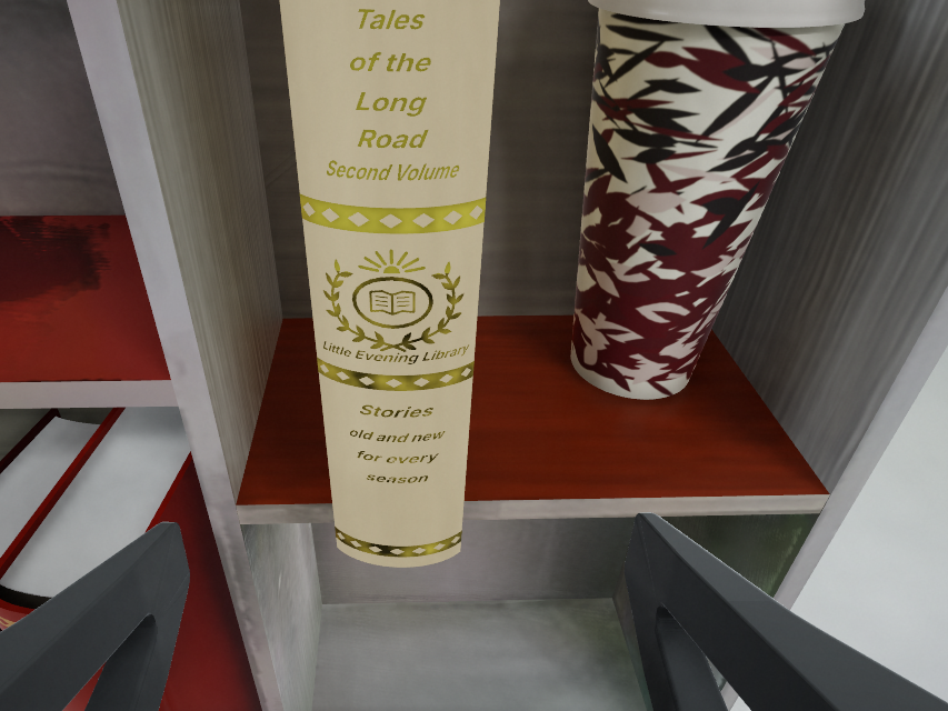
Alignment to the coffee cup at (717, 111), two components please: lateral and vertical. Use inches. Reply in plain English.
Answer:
The move is 4.1 in right and 1.9 in up.
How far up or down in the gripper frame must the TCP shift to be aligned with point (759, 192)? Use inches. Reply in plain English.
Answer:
The up/down move of the end effector in its own frame that lines it up with point (759, 192) is 0.7 in up.
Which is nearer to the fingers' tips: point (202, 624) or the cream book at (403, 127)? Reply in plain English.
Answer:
The answer is the cream book at (403, 127).
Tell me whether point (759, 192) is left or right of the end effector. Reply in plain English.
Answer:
Easy: right.
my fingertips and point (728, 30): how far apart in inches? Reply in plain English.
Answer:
7.7 in.
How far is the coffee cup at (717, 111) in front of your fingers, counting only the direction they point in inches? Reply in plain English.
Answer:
6.1 in from the fingertips.
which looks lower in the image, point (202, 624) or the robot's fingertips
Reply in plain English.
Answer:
In the image, point (202, 624) appears lower than the robot's fingertips.
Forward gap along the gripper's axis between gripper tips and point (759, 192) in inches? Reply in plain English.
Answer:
6.6 in forward.
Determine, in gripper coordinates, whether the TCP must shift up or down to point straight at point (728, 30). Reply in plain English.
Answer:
In the gripper's frame, pointing straight at point (728, 30) requires the gripper to move up.
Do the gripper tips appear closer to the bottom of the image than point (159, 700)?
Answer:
No.
